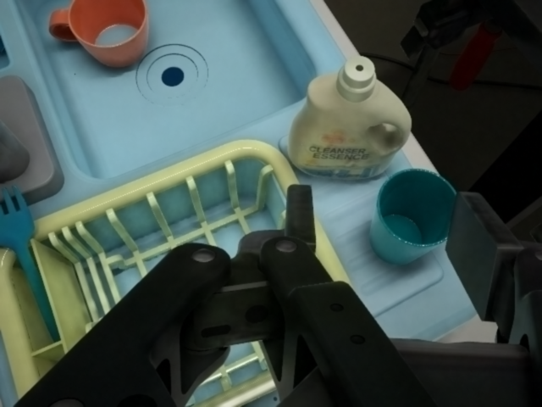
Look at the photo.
Q1. how much to nudge the hand left or right for the orange mug at [111, 13]
(a) 16.9 cm to the right
(b) 16.9 cm to the left
A1. (b) 16.9 cm to the left

Q2. the move, not forward, that aims the claw at the spot at [262, 34]?
(a) 4.8 cm to the right, 1.2 cm up
(b) 4.8 cm to the left, 1.2 cm up
A2. (b) 4.8 cm to the left, 1.2 cm up

Q3. Is the tool tip left of the yellow-green dish rack at [21, 341]?
(a) No
(b) Yes
A3. (a) No

Q4. Is the teal toy tumbler at [411, 224] positioned to the left or right of the gripper in this frame?
(a) right
(b) left
A4. (a) right

Q5. fingertips to the yellow-green dish rack at [21, 341], forward component along the tool axis only?
(a) 12.1 cm
(b) 4.5 cm
(c) 2.8 cm
(d) 7.4 cm
A5. (d) 7.4 cm

Q6. Would you say the spot at [79, 335] is less than 10 cm from the gripper's fingertips?
(a) No
(b) Yes
A6. (a) No

Q7. Tell me the along-axis distance from the gripper's tips to the teal toy tumbler at [411, 224].
(a) 4.6 cm
(b) 12.9 cm
(c) 2.8 cm
(d) 7.7 cm
A7. (b) 12.9 cm

